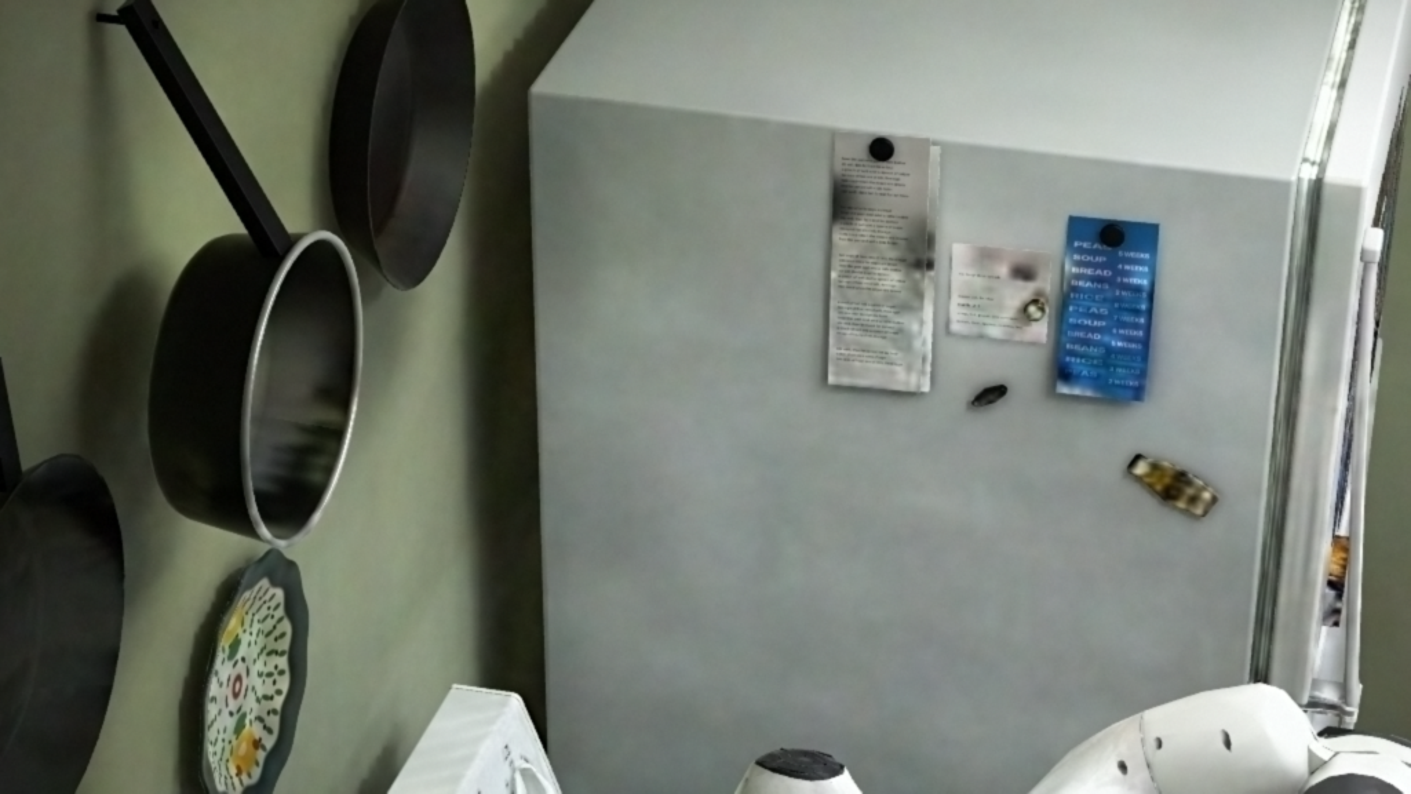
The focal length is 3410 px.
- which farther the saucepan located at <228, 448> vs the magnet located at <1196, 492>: the magnet
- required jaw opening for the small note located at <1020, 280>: 0.3ft
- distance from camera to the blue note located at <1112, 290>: 9.7ft
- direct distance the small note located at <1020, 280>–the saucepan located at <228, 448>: 3.0ft
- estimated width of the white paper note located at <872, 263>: 0.3ft
